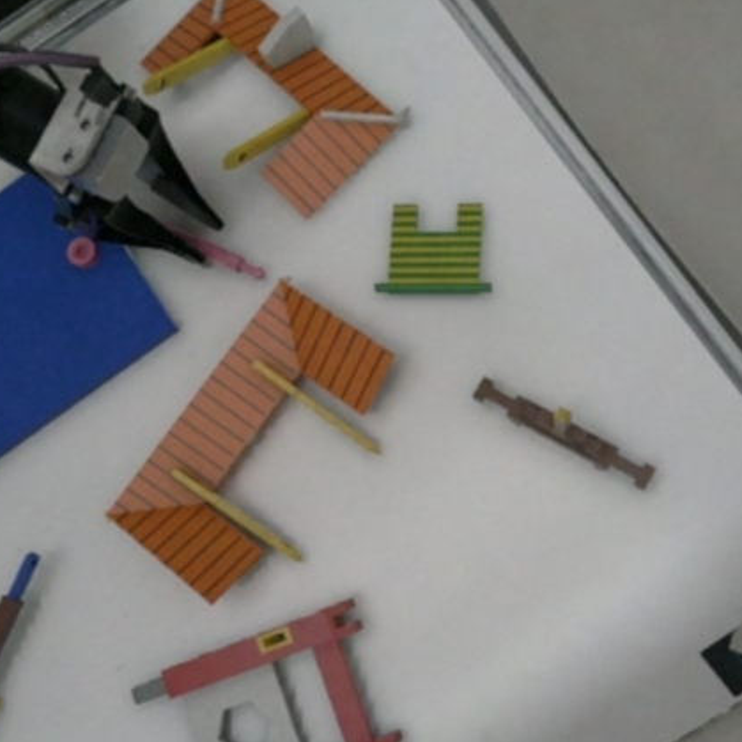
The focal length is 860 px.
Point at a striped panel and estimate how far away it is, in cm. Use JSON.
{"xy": [422, 271], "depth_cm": 62.1}
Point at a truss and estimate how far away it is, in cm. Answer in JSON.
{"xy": [574, 441], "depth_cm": 55.6}
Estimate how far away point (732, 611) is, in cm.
55.7
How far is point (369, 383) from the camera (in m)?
0.58
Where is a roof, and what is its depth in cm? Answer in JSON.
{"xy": [170, 525], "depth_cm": 58.5}
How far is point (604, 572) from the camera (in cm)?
57.3
